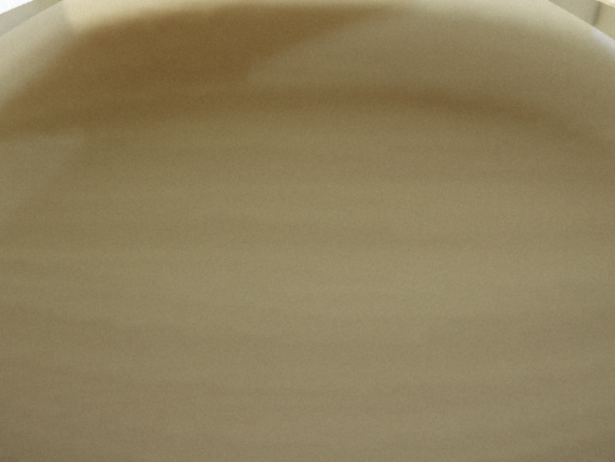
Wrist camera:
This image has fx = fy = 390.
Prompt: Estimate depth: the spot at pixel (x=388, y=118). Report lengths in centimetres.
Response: Close to 7.0 centimetres.

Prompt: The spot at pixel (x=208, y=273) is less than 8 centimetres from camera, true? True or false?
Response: true

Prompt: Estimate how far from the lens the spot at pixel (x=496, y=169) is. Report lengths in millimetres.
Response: Roughly 59 millimetres from the viewpoint.

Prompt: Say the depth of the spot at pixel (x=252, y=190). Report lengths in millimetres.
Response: 55 millimetres or so.

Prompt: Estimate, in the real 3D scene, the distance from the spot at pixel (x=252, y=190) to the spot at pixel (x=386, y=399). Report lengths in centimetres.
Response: Around 3.4 centimetres.

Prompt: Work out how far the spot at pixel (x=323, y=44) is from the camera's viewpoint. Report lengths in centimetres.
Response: The depth is 9.9 centimetres.

